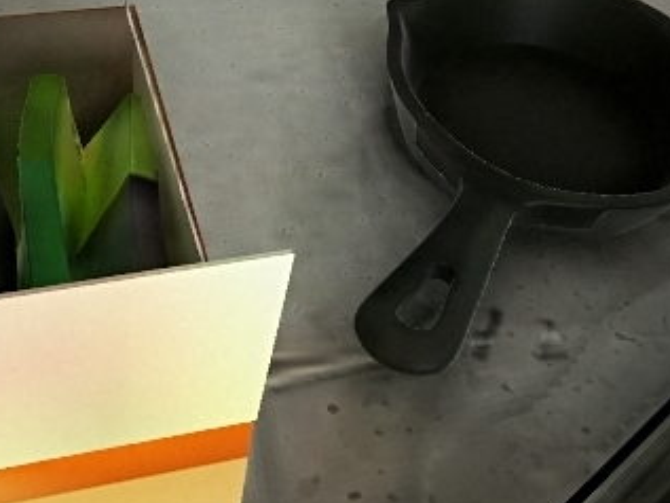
The distance between the camera and the small black pan at 501,70 comes out to 29.9 centimeters.
The vector from the small black pan at 501,70 to the spot at 149,411 has a length of 23.4 centimeters.
The scene depth at the spot at 3,180 is 15.3 centimeters.
Looking through the camera, the spot at 594,1 is about 29.8 centimeters away.
Measured from the camera, the spot at 573,212 is 23.9 centimeters away.
Between the spot at 149,411 and the spot at 375,225, the one lying at greater depth is the spot at 375,225.
The estimated depth of the spot at 265,64 from the camera is 29.2 centimeters.
